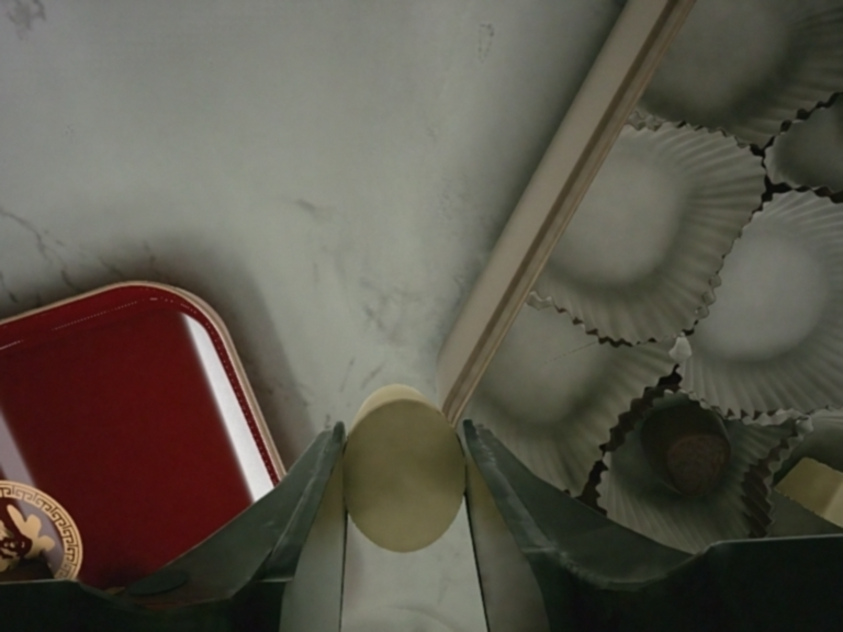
How far apart are the jaw tips and the white square chocolate near <828, 483>? Answer in a sentence.
From the end effector fingertips to the white square chocolate near <828, 483> it is 177 millimetres.
Relative to the TCP, is the dark brown chocolate near <685, 441> off to the right? Reply YES or NO.
YES
How far sideways must you move the gripper to be aligned with the beige box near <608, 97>? Answer in a sentence.
The left/right gap between the gripper fingers and the beige box measures 59 millimetres right.
